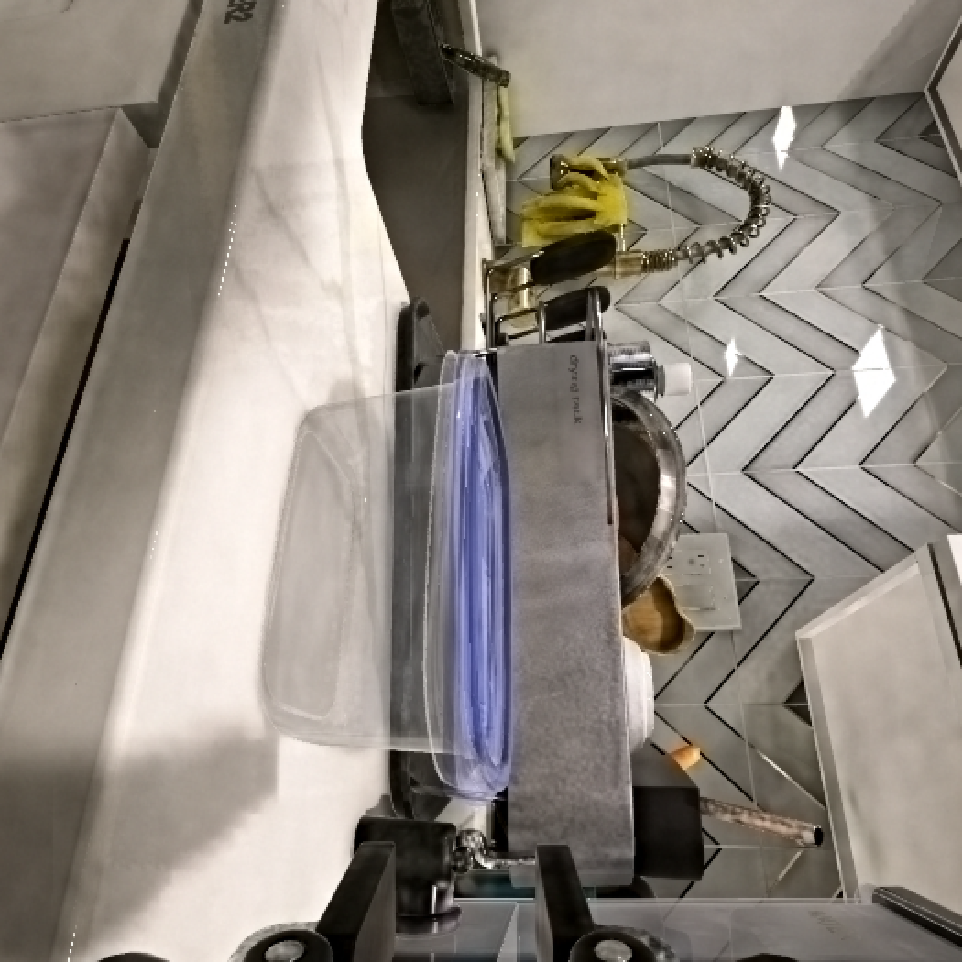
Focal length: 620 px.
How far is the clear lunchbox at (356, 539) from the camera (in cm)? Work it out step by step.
Real size ≈ 12.4 cm
Endpoints: (349, 747), (361, 397)
Size in the image = √((361 − 349)² + (747 − 397)²) = 350 px
Depth = focal length × real size / size in the image = 620 × 12.4 / 350 = 22.0 cm
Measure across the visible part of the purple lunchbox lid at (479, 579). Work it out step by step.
Real size ≈ 15.1 cm
Endpoints: (476, 807), (482, 359)
Size in the image = √((482 − 476)² + (807 − 359)²) = 448 px
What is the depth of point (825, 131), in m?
1.040
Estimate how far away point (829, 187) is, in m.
0.992
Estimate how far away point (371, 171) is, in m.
0.921
